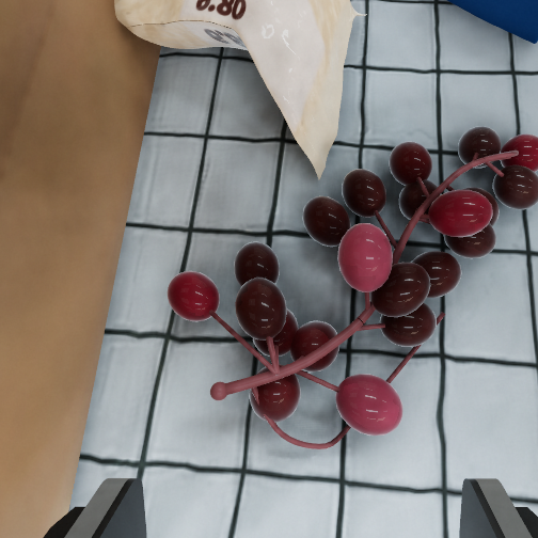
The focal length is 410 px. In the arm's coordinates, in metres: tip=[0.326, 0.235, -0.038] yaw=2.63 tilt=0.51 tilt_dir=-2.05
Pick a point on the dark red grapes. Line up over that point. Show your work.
Dark red grapes: pixel (257, 260)
Where the gripper would land: (311, 454)
Error right in the image ≈ -0.020 m
Error up in the image ≈ 0.070 m
Image right, in the arm's axes = (cos(yaw), sin(yaw)) = (cos(2.63), sin(2.63)) = (-0.872, 0.490)
Image up, in the arm's axes = (-sin(yaw), cos(yaw)) = (-0.490, -0.872)
Move = error right × image right + error up × image up = -0.020 × (-0.872, 0.490) + 0.070 × (-0.490, -0.872) = (-0.017, -0.071) m
New position = tip + move = (0.326, 0.235) + (-0.017, -0.071) = (0.309, 0.164) m
Length of the move = √((-0.017)² + (-0.071)²) = 0.073 m
Lined up before moving (within 0.02 m)? 0.073 ≥ 0.02, so no
